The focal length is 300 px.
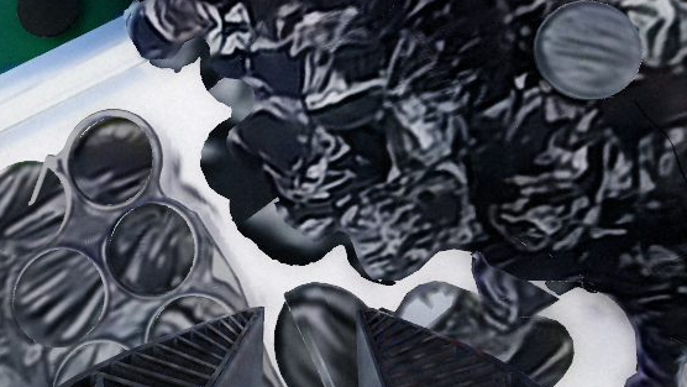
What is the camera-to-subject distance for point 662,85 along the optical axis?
12.3cm

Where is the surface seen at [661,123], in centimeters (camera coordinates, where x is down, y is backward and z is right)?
(-2.7, -12.1, 11.7)

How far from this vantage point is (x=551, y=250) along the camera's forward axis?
13.0 centimetres

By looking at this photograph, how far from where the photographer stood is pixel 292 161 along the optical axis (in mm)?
123

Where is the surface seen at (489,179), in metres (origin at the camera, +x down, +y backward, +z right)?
(-0.006, -0.126, 0.057)

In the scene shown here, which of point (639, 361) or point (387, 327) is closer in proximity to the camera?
point (387, 327)

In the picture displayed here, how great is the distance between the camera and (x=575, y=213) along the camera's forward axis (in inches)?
4.83

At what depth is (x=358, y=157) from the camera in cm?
12.3

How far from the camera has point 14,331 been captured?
0.382ft

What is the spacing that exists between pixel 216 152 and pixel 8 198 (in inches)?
3.50

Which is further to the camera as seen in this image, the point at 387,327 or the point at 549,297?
the point at 549,297

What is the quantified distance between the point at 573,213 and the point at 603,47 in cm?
6.4

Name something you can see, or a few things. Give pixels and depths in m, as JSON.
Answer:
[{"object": "dark grey disc", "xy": [320, 322], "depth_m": 0.080}, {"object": "black disc", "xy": [36, 3], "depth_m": 0.129}]

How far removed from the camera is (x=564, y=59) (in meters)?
0.120

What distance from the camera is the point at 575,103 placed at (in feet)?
0.401

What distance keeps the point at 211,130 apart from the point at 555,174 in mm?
139

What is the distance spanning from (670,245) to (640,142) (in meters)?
0.039
